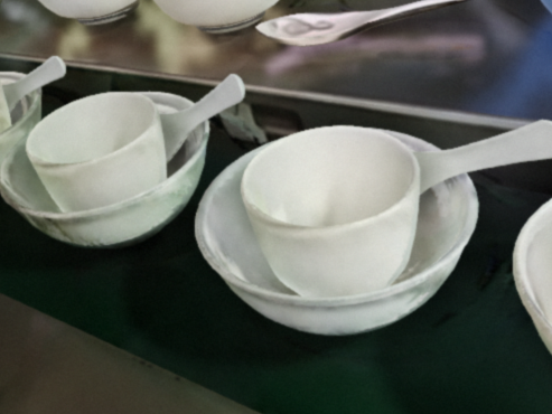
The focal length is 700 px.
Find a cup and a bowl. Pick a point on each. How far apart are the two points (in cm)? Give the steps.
Cup: pixel (292, 191), depth ≈ 32.1 cm
Bowl: pixel (245, 1), depth ≈ 44.8 cm
Offset in the image plane ≈ 11.5 cm
Depth offset = 44.8 − 32.1 = 12.7 cm
Straight-line distance = √(offset in the image plane² + depth offset²) = √(11.5² + 12.7²) = 17.1 cm
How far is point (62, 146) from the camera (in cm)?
39.1
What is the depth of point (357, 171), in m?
0.314
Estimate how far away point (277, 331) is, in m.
0.306
